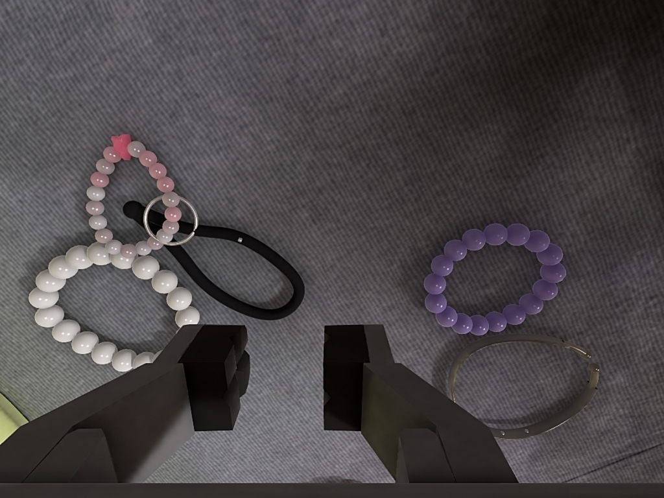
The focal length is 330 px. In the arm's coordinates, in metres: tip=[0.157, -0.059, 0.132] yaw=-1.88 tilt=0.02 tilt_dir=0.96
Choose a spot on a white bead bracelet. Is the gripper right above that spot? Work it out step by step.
White bead bracelet: at (70, 332)
Where the gripper would land: (310, 254)
Gap right in the image ~ -0.118 m
Gap up in the image ~ -0.039 m
Image right, in the arm's axes = (cos(yaw), sin(yaw)) = (cos(-1.88), sin(-1.88)) = (-0.304, -0.953)
Image up, in the arm's axes = (-sin(yaw), cos(yaw)) = (0.953, -0.304)
Move = gap right * image right + gap up * image up = -0.118 * (-0.304, -0.953) + (-0.039) * (0.953, -0.304) = (-0.001, 0.124) m
Target = tip + move = (0.157, -0.059) + (-0.001, 0.124) = (0.156, 0.065) m
Distance to move = sqrt((-0.001)**2 + 0.124**2) = 0.124 m
Lined up (within 0.02 m)? 0.124 >= 0.02, so no
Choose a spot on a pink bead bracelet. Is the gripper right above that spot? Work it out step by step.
Pink bead bracelet: at (166, 233)
Where the gripper would land: (310, 254)
Gap right in the image ~ -0.060 m
Gap up in the image ~ 0.013 m
Image right, in the arm's axes = (cos(yaw), sin(yaw)) = (cos(-1.88), sin(-1.88)) = (-0.304, -0.953)
Image up, in the arm's axes = (-sin(yaw), cos(yaw)) = (0.953, -0.304)
Move = gap right * image right + gap up * image up = -0.060 * (-0.304, -0.953) + 0.013 * (0.953, -0.304) = (0.031, 0.053) m
Target = tip + move = (0.157, -0.059) + (0.031, 0.053) = (0.188, -0.006) m
Distance to move = sqrt(0.031**2 + 0.053**2) = 0.061 m
Lined up (within 0.02 m)? 0.061 >= 0.02, so no
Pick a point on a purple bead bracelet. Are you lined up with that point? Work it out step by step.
Purple bead bracelet: at (514, 235)
Where the gripper would land: (310, 254)
Gap right in the image ~ 0.088 m
Gap up in the image ~ 0.012 m
Image right, in the arm's axes = (cos(yaw), sin(yaw)) = (cos(-1.88), sin(-1.88)) = (-0.304, -0.953)
Image up, in the arm's axes = (-sin(yaw), cos(yaw)) = (0.953, -0.304)
Move = gap right * image right + gap up * image up = 0.088 * (-0.304, -0.953) + 0.012 * (0.953, -0.304) = (-0.015, -0.088) m
Target = tip + move = (0.157, -0.059) + (-0.015, -0.088) = (0.142, -0.147) m
Distance to move = sqrt((-0.015)**2 + (-0.088)**2) = 0.089 m
Lined up (within 0.02 m)? 0.089 >= 0.02, so no
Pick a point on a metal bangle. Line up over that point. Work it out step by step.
Metal bangle: at (584, 400)
Where the gripper would land: (310, 254)
Gap right in the image ~ 0.142 m
Gap up in the image ~ -0.077 m
Image right, in the arm's axes = (cos(yaw), sin(yaw)) = (cos(-1.88), sin(-1.88)) = (-0.304, -0.953)
Image up, in the arm's axes = (-sin(yaw), cos(yaw)) = (0.953, -0.304)
Move = gap right * image right + gap up * image up = 0.142 * (-0.304, -0.953) + (-0.077) * (0.953, -0.304) = (-0.117, -0.112) m
Target = tip + move = (0.157, -0.059) + (-0.117, -0.112) = (0.040, -0.171) m
Distance to move = sqrt((-0.117)**2 + (-0.112)**2) = 0.162 m
Already lined up (within 0.02 m)? 0.162 >= 0.02, so no
